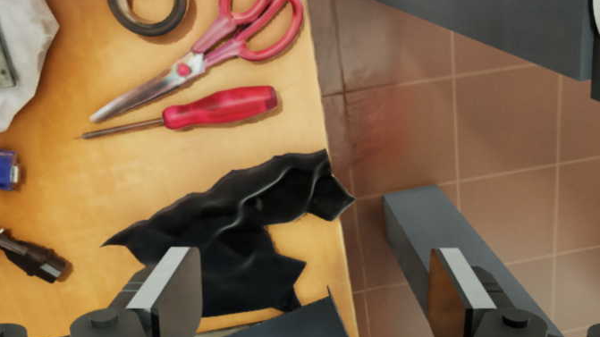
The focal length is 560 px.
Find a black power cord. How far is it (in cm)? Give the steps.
Location: (42, 269)
Edge pixels: (22, 270), (34, 245)
Span in pixels = √((34 - 22)² + (270 - 245)²) = 28 px
Real span ≈ 2.4 cm
Distance = focal length × real span / span in pixels = 560 × 2.4 / 28 = 48.0 cm
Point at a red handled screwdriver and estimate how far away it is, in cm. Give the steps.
Location: (263, 97)
Edge pixels: (73, 139), (277, 95)
Span in pixels = √((277 - 73)² + (139 - 95)²) = 209 px
Real span ≈ 18.0 cm
Distance = focal length × real span / span in pixels = 560 × 18.0 / 209 = 48.2 cm
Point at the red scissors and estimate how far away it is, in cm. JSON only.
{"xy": [181, 68], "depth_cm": 47.1}
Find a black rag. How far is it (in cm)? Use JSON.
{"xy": [238, 263], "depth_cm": 52.7}
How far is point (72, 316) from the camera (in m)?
0.55
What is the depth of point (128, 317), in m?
0.11
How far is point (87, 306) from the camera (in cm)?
55.1
